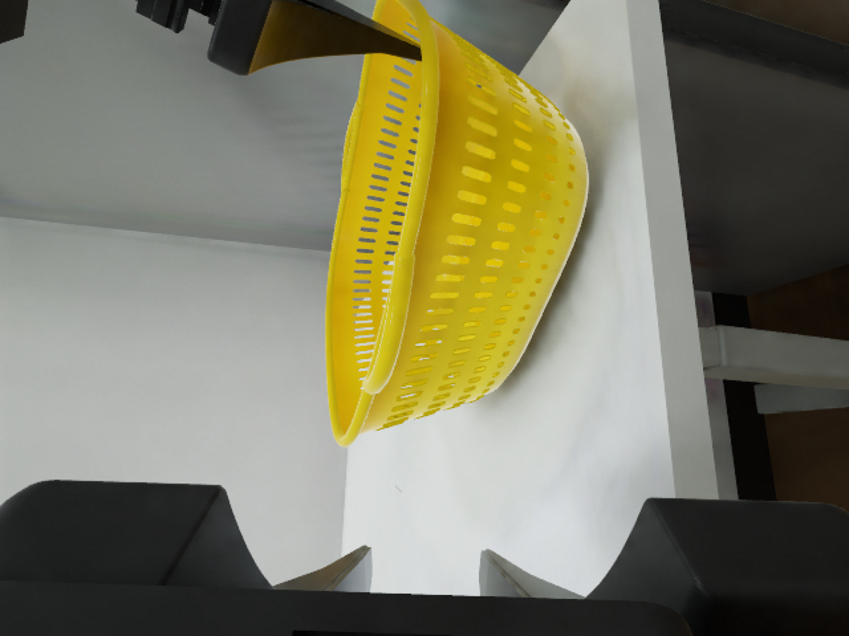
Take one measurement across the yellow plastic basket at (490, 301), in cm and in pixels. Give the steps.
Physical size ≈ 14.9 cm
Opposite edges: (435, 411), (481, 50)
Size in the image = √((481 − 435)² + (411 − 50)²) = 364 px
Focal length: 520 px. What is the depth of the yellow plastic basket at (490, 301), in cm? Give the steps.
Depth = focal length × physical size ÷ size in the image = 520 × 14.9 ÷ 364 = 21.3 cm
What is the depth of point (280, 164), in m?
0.53
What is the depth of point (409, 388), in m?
0.22
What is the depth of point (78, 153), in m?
0.51
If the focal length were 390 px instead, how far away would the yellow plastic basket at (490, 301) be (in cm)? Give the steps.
Depth = focal length × physical size ÷ size in the image = 390 × 14.9 ÷ 364 = 16.0 cm
